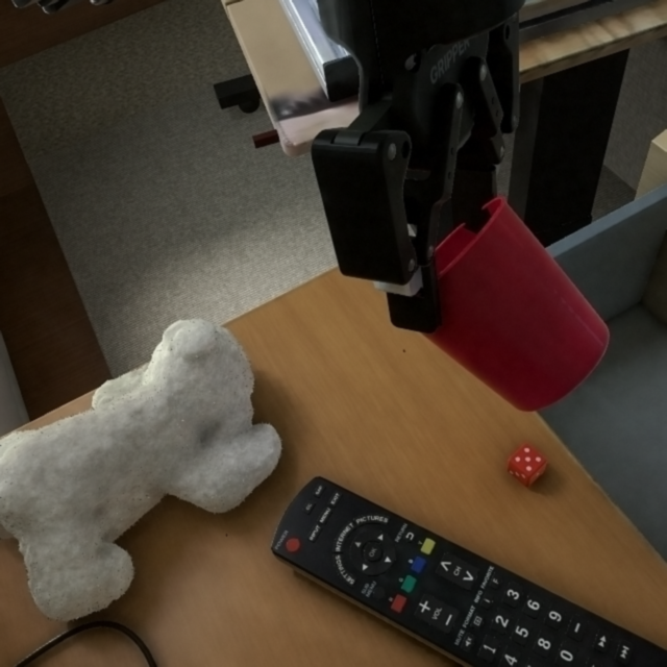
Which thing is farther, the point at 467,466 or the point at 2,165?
the point at 2,165

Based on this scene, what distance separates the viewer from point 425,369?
461 mm

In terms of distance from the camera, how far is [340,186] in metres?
0.246

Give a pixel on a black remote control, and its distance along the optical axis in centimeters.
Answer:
[502,603], 35.1 centimeters

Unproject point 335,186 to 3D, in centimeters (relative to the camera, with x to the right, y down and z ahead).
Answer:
(0.1, -5.0, 24.8)

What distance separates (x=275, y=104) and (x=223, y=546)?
0.434 metres

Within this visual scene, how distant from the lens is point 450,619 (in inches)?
13.75

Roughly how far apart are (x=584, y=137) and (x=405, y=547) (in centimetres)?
61.7

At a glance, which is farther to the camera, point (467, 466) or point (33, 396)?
point (33, 396)

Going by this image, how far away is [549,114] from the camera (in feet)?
2.577

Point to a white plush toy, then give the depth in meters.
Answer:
(112, 482), 0.374 meters

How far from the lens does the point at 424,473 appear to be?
0.421m

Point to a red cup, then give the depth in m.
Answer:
[524,305], 0.307 m

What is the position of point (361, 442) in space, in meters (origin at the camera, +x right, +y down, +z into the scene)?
(0.017, 0.066, 0.438)

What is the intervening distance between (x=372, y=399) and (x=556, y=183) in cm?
53.2

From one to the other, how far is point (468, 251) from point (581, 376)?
0.075 meters

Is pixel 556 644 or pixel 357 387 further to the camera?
pixel 357 387

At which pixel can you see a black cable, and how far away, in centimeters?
(71, 632), 38.7 centimeters

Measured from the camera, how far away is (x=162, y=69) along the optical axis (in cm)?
197.6

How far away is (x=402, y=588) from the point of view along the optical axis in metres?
0.361

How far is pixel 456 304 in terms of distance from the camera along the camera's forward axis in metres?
0.308
